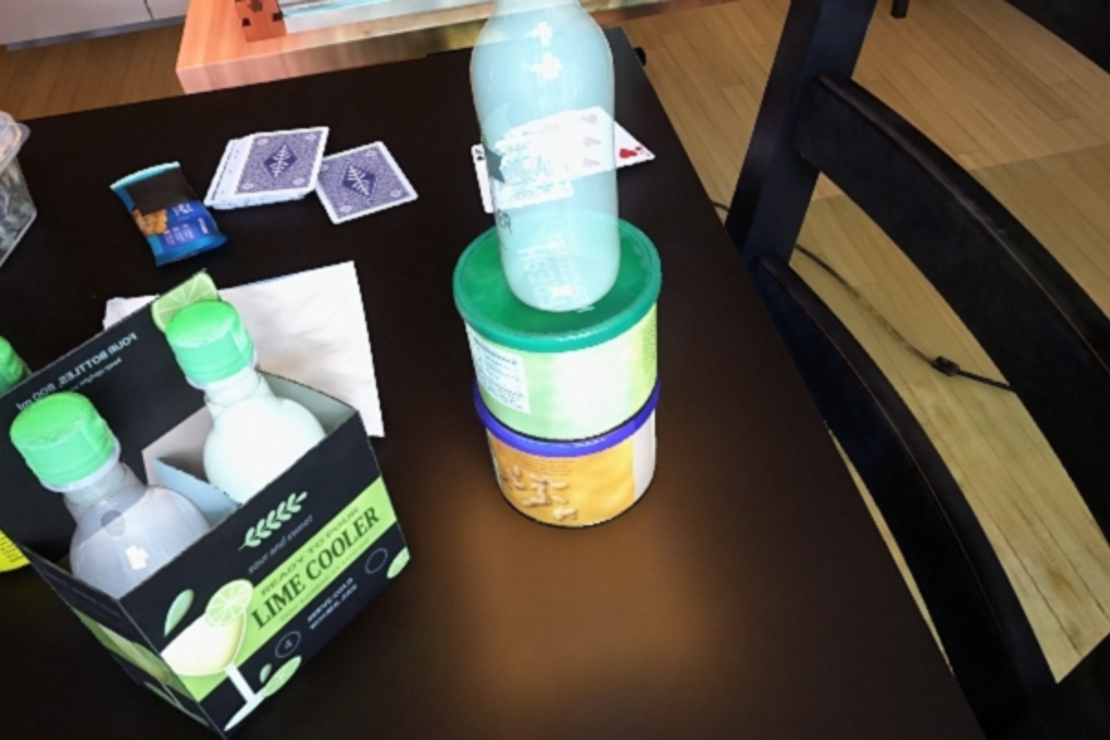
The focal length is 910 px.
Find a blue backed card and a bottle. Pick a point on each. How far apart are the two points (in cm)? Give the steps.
Blue backed card: at (375, 190), depth ≈ 66.2 cm
Bottle: at (553, 160), depth ≈ 30.8 cm
Offset in the image plane ≈ 15.2 cm
Depth offset = 66.2 − 30.8 = 35.4 cm
Total distance = √(offset in the image plane² + depth offset²) = √(15.2² + 35.4²) = 38.5 cm
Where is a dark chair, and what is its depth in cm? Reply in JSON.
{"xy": [1065, 373], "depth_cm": 37.7}
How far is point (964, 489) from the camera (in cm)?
133.9
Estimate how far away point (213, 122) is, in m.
0.754
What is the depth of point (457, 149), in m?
0.695
